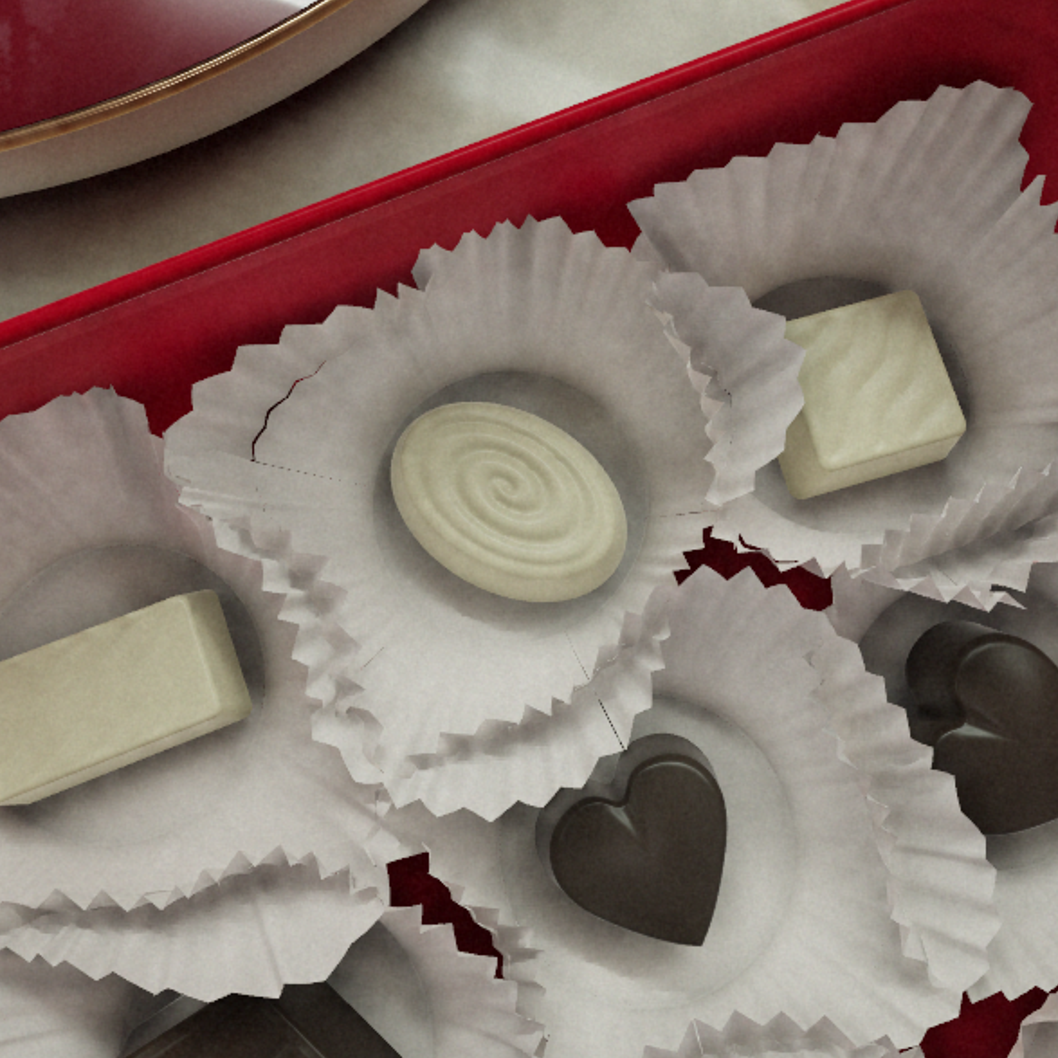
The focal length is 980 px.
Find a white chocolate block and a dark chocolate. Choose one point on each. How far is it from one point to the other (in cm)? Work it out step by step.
White chocolate block: at (82, 682), depth ≈ 13.5 cm
Dark chocolate: at (593, 839), depth ≈ 13.2 cm
Gap across the image ≈ 7.3 cm
Depth gap = 13.5 − 13.2 = 0.3 cm
Total distance = √(gap across the image² + depth gap²) = √(7.3² + 0.3²) = 7.3 cm
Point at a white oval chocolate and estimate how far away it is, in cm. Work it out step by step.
Pixel: (518, 523)
Edge pixels: (396, 446), (621, 558)
Span in the image = √((621 − 396)² + (558 − 446)²) = 251 px
True span ≈ 3.7 cm
Depth = focal length × true span / span in the image = 980 × 3.7 / 251 = 14.4 cm
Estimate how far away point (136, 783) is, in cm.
14.4
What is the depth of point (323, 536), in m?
0.14
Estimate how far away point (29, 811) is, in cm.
14.2
